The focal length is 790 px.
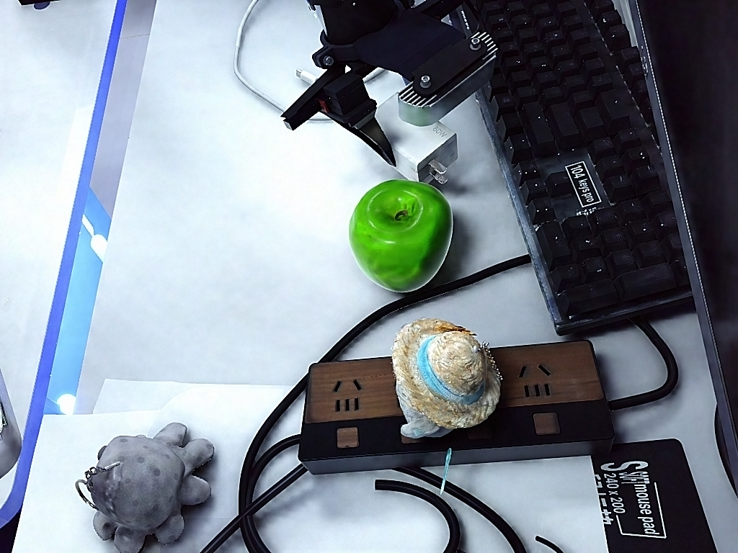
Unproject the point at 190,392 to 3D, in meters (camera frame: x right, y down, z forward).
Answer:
(-0.133, 0.087, 0.590)

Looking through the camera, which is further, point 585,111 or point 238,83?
point 238,83

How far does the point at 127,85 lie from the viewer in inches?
75.26

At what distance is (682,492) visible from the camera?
1.626ft

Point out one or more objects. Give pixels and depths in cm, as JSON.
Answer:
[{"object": "black cable", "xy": [470, 279], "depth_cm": 59.6}, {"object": "white charging cable", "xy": [277, 104], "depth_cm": 73.0}, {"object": "green apple", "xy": [416, 226], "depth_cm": 55.3}, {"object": "grey plush octopus", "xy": [130, 474], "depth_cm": 49.9}, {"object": "small figurine", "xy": [437, 389], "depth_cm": 46.7}]

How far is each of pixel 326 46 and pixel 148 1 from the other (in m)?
1.701

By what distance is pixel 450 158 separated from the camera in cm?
63.1

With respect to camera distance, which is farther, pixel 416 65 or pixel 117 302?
pixel 117 302

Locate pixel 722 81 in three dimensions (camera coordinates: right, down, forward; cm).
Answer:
(16.1, -8.9, 36.1)

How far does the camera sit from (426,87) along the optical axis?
1.655 ft

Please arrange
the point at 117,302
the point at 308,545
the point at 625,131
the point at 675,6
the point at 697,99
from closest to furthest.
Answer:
the point at 697,99 → the point at 675,6 → the point at 308,545 → the point at 625,131 → the point at 117,302

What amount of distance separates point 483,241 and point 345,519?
9.31 inches

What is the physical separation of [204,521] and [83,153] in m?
0.392

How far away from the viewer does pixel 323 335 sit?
0.601m

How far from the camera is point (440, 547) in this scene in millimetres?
502

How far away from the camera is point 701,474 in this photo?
0.501m

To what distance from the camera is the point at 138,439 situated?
52.2 cm

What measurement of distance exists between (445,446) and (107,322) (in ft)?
0.997
